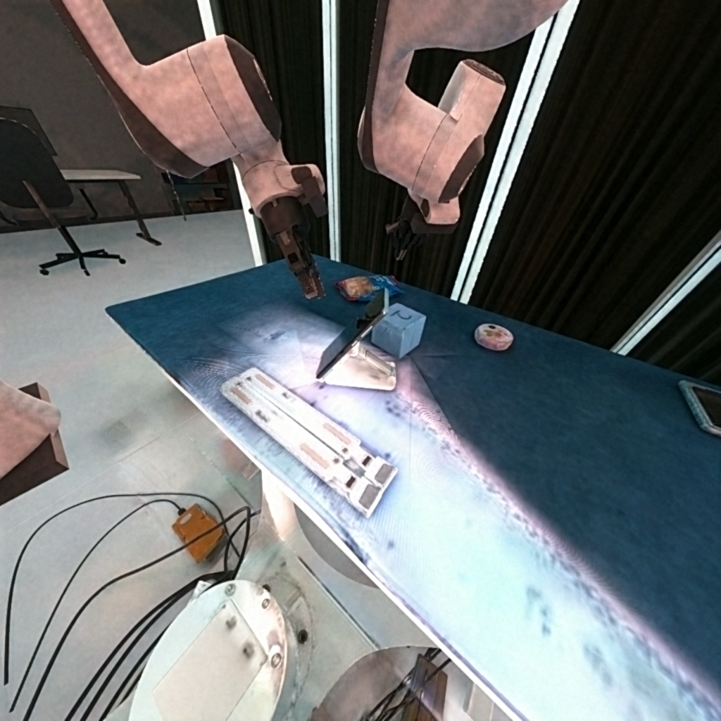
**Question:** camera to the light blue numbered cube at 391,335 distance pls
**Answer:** 434 mm

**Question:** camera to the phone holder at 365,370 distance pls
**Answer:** 411 mm

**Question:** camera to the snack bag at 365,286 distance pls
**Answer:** 616 mm

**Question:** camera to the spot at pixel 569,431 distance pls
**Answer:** 349 mm

